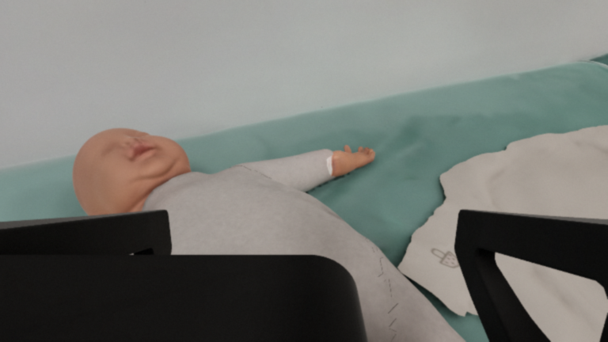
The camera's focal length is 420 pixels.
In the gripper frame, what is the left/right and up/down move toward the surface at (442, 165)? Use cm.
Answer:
Move 16.8 centimetres right and 9.7 centimetres down.
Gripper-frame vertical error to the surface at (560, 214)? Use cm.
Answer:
The up/down move of the end effector in its own frame that lines it up with the surface at (560, 214) is 11.8 centimetres down.
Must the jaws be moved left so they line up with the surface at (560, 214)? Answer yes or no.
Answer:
No
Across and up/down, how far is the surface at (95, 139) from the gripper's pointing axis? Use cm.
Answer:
The gripper should go 19.4 centimetres left and 3.5 centimetres down.
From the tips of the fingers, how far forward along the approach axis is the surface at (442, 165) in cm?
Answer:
Looks like 37.1 centimetres.
